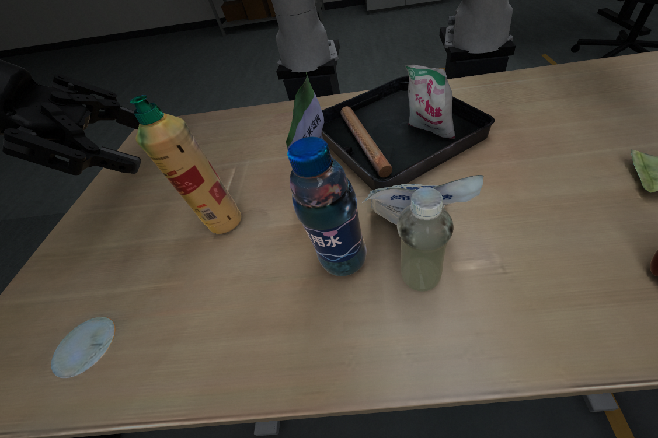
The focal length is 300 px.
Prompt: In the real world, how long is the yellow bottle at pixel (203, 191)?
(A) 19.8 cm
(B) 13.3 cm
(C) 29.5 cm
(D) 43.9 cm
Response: A

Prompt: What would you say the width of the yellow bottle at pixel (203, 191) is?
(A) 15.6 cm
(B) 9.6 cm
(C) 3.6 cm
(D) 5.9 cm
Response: D

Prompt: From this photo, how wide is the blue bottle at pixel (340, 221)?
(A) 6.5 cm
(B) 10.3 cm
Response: A

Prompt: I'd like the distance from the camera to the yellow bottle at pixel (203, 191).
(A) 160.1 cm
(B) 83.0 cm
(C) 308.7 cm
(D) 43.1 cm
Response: D

